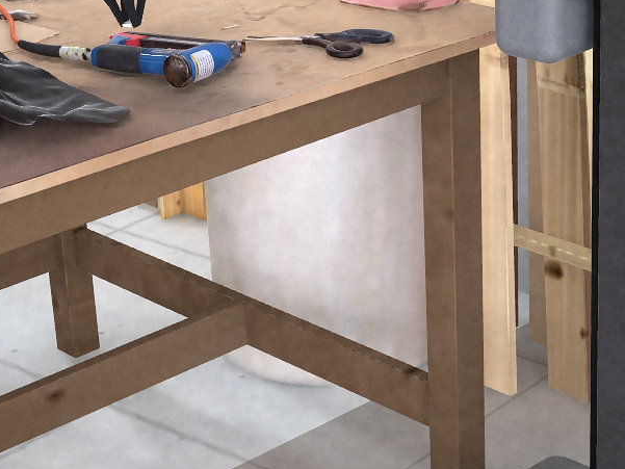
> Depth-wise, which is further back, the black sheet @ (19, 94) or the spot at pixel (249, 191)?
The spot at pixel (249, 191)
> Depth ordering question: the scissors @ (378, 34) in front of the spot at pixel (265, 284) relative to the camera? Yes or no?
Yes
> Who is nearer to the camera, the spot at pixel (465, 22) or the spot at pixel (203, 355)?
The spot at pixel (465, 22)
> So is the spot at pixel (446, 96) further from the camera than 6 m, would you say? Yes or no?
No
> What's the z-distance of the spot at pixel (557, 57) from the camera?
1.96 m
> How far does the spot at pixel (283, 137) lie from the point of view of this shot?
2.23 m
> If I drew a straight line from the black sheet @ (19, 94) to the scissors @ (378, 34), how long would it be?
0.49 m
